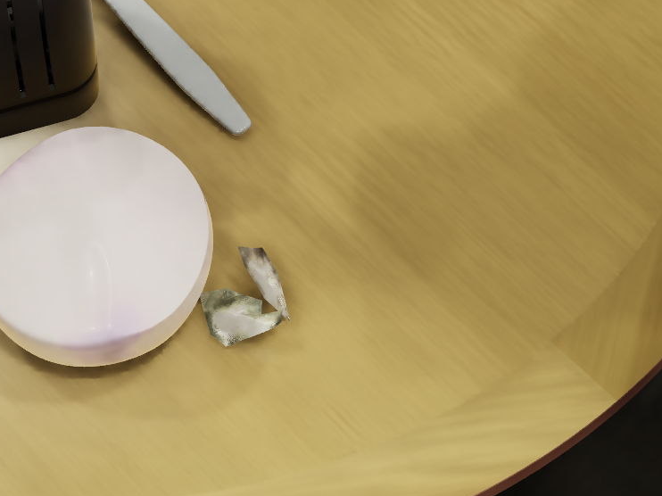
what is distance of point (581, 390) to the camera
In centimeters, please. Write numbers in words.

one hundred one centimetres

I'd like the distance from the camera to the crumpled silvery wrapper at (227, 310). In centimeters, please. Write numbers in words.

one hundred one centimetres

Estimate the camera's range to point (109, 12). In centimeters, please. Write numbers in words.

one hundred nine centimetres

